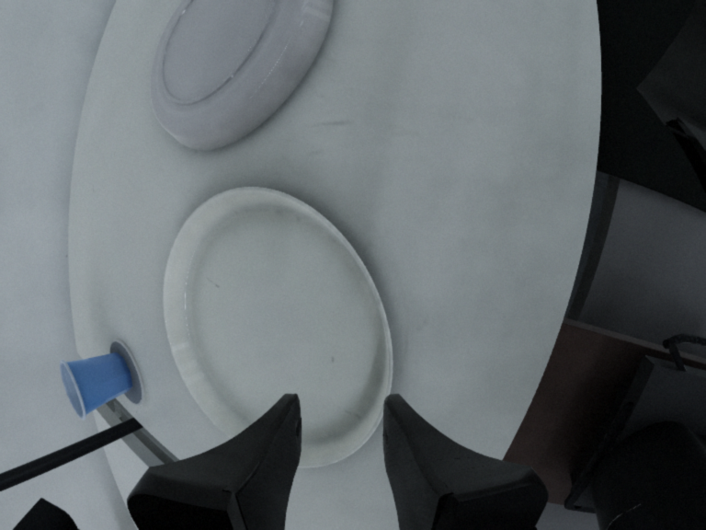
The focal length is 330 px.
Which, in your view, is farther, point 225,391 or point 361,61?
point 225,391

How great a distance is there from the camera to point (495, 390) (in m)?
0.153

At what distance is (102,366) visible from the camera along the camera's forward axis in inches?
10.87

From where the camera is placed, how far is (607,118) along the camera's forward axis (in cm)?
14.0

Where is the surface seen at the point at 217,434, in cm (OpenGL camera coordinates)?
(-12.4, -15.5, -25.3)

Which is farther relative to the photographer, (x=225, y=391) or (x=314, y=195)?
(x=225, y=391)

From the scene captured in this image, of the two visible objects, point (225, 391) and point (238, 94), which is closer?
point (238, 94)

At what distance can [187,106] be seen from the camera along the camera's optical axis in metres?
0.194

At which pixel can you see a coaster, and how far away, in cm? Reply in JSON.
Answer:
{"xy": [140, 388], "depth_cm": 30.1}

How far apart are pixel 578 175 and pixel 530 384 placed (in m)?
0.107

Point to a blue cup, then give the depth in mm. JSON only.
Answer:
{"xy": [99, 386], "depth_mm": 261}

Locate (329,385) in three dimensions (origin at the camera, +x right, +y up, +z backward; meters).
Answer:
(-0.014, -0.074, -0.190)

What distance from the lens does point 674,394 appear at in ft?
0.334

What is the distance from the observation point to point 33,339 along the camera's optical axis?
33.4 cm

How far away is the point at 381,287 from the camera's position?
17.4 cm

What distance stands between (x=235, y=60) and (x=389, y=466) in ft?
0.757

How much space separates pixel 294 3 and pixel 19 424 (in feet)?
2.301

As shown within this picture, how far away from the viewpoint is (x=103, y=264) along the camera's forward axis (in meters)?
0.314

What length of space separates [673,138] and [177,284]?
1.191 feet

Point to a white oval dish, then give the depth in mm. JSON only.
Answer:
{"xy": [254, 276], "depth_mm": 204}
